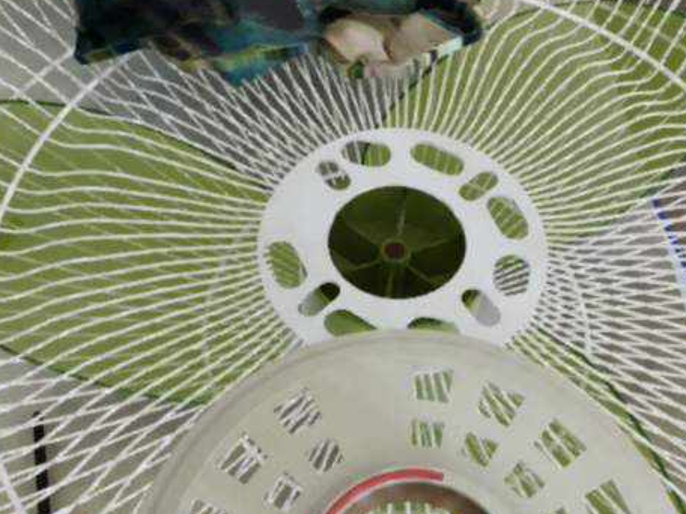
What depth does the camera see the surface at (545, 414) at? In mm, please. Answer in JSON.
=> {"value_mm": 156}
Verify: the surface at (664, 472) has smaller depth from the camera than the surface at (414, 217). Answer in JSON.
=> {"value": true}
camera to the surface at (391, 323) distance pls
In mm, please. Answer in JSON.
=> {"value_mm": 224}
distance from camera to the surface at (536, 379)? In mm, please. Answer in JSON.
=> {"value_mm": 161}
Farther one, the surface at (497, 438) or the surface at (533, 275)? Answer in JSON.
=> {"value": "surface at (533, 275)"}
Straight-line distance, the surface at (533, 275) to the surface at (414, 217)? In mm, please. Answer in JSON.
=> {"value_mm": 67}
